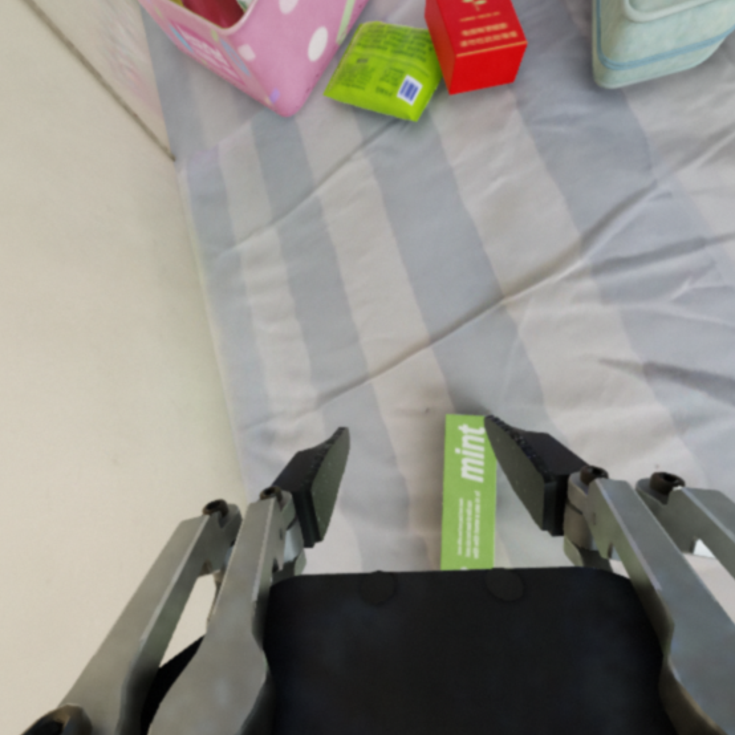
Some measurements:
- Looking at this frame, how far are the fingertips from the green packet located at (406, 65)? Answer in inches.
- 11.7 in
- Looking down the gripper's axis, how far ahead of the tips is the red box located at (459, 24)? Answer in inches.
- 5.1 in
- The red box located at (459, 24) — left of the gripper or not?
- no
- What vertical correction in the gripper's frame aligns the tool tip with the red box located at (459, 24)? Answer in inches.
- up: 10.1 in
